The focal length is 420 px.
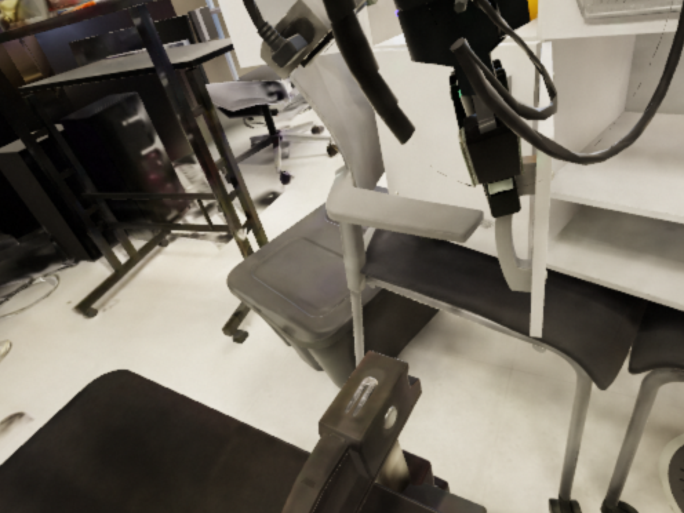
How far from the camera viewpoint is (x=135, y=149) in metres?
1.828

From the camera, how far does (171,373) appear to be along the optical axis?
4.228 ft

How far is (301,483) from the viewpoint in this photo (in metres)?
0.125

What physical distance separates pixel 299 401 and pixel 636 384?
0.797m

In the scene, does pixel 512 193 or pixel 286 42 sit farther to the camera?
pixel 512 193

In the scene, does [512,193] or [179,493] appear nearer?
[179,493]

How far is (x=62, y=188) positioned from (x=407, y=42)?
5.250 feet

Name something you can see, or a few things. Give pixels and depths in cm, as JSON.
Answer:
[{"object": "cabinet door", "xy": [517, 268], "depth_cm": 35.2}]

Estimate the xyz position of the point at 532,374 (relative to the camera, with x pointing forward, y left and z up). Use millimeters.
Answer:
(1016, -466, -287)

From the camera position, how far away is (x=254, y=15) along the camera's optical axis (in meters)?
0.193

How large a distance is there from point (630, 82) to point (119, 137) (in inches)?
69.81

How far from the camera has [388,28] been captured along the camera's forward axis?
0.602 m

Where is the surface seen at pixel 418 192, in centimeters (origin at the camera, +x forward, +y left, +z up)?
(67.0, -12.3, 10.3)

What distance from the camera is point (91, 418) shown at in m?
0.223

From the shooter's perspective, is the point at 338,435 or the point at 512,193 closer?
the point at 338,435

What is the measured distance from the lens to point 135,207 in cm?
183.5

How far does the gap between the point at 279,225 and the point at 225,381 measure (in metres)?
0.836

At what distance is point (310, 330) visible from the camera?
919 mm
